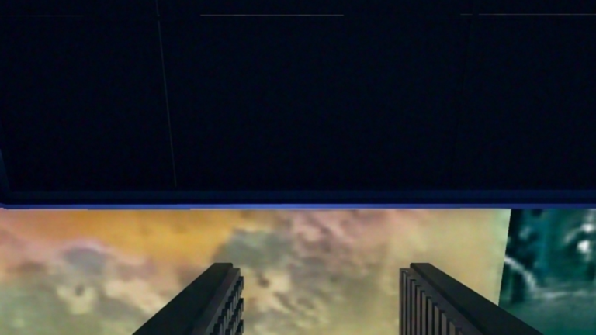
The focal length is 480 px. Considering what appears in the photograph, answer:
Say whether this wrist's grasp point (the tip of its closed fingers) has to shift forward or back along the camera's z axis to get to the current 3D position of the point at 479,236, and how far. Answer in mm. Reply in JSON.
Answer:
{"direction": "forward", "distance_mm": 18}

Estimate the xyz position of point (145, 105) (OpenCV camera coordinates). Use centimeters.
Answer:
(-3.5, -1.4, 10.9)

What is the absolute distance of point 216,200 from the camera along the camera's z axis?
4.47 inches

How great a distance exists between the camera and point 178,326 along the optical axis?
7.1 cm

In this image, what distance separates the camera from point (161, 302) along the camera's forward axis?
0.460 feet

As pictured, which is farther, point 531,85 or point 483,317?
point 531,85

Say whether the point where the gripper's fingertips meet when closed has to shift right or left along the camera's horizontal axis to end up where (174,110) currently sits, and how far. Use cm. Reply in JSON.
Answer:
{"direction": "left", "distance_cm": 3.4}

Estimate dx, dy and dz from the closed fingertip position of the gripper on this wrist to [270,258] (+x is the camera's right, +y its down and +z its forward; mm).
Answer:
(-14, -9, 21)

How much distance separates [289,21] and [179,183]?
4.7 centimetres

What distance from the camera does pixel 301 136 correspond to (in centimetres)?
11.2

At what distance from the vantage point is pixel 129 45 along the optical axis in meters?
0.104

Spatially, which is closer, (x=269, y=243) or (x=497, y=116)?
(x=497, y=116)

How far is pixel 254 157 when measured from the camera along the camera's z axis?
114mm

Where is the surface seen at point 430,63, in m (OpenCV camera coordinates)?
(0.029, -0.023, 0.105)

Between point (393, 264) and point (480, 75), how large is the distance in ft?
0.189

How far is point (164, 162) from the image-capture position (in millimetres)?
114

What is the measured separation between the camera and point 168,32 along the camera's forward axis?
4.06 inches

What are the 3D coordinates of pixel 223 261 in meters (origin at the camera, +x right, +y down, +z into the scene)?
(-0.021, 0.027, 0.135)

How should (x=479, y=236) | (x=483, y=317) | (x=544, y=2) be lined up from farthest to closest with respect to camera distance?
(x=479, y=236)
(x=544, y=2)
(x=483, y=317)

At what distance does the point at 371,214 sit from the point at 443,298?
43 mm

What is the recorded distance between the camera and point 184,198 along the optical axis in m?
0.115

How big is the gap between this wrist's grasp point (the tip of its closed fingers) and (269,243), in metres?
0.027

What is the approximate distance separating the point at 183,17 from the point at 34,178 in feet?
0.180

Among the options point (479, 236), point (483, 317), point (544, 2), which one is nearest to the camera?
point (483, 317)

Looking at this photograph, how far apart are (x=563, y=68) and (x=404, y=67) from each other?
35mm

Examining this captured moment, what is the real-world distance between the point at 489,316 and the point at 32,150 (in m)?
0.105
